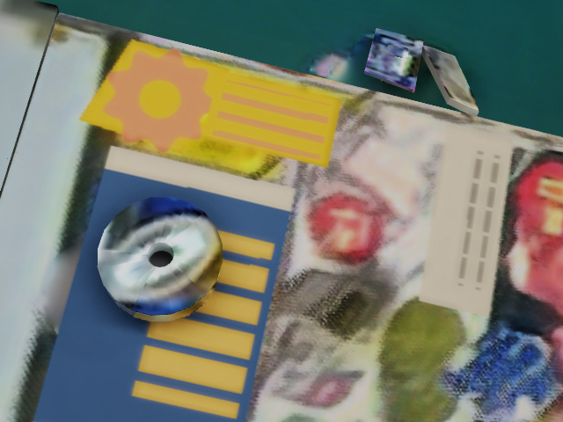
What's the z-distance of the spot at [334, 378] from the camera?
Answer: approx. 320 mm
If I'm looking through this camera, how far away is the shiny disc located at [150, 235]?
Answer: approx. 312 mm
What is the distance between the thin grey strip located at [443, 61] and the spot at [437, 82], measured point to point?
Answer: approx. 18 mm
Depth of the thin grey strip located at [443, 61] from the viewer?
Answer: approx. 377 mm
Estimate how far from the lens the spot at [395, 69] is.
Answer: approx. 366 mm
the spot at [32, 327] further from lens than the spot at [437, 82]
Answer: no
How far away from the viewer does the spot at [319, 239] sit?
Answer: approx. 333 mm
